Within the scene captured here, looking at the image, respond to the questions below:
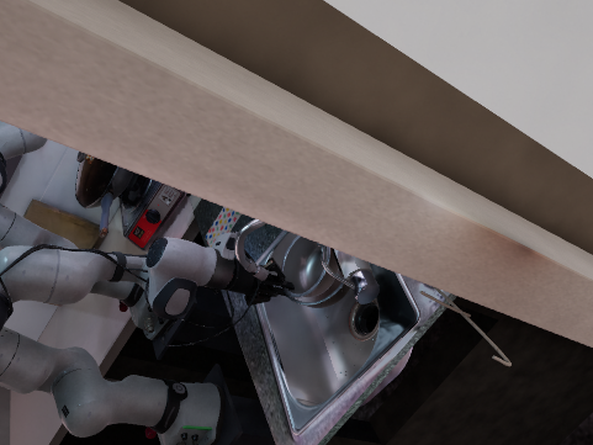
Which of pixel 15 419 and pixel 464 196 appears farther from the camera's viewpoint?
pixel 15 419

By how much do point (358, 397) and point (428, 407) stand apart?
0.224 metres

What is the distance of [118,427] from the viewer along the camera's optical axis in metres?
3.125

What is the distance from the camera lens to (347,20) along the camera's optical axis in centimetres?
93.6

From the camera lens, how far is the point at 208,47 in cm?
89.2

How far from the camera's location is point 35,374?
4.483 ft

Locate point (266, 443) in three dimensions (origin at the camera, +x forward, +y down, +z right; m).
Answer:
(1.702, 0.570, -0.076)

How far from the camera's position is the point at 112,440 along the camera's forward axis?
9.967 feet

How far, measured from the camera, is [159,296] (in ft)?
4.638

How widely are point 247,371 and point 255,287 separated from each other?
1376 mm

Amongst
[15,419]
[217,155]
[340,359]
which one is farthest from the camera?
[15,419]

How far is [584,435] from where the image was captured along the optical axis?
67.60 inches

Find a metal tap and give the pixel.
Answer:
[366, 290]

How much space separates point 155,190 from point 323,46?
136.4cm

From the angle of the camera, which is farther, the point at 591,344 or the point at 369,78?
the point at 591,344

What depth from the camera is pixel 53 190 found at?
257.6cm

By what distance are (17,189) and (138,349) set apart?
2.527ft

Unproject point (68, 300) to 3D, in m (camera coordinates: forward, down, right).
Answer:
(1.324, 0.156, -0.458)
